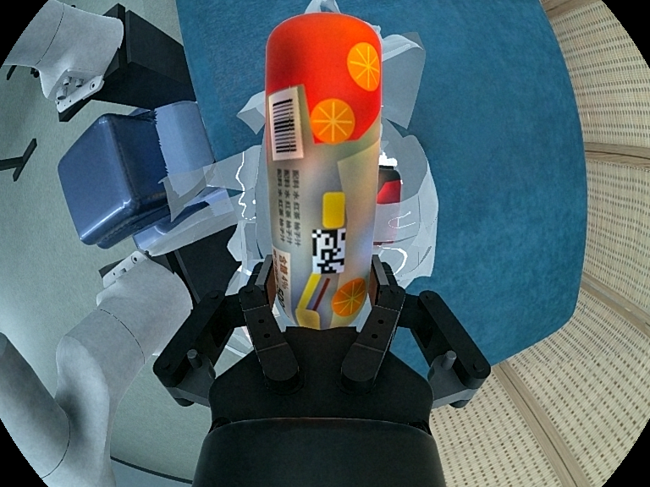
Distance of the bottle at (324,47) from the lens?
8.6 cm or so.
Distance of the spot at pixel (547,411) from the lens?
50.3 cm or so.
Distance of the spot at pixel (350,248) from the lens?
12.8 cm or so.
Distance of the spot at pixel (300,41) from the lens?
8.5 cm or so.
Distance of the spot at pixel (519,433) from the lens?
52.9 cm or so.
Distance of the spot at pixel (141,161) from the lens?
36.6 cm or so.
